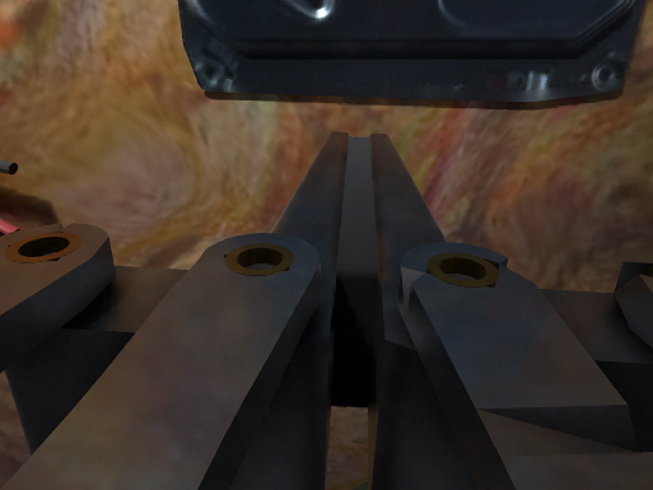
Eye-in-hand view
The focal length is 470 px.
The gripper needs to line up with the surface at x=470, y=43; what side-to-side move does that take? [cm] Use signs: + is right. -> +2.4
need to line up on the surface at x=285, y=5, how much each way
[cm] Use signs: + is right and up. -> -1.6, +3.8
In this picture, how far from the camera is the surface at x=470, y=43? [cm] -> 10.4
how much further forward from the fingertips to the surface at x=285, y=5
[cm] -> 0.5
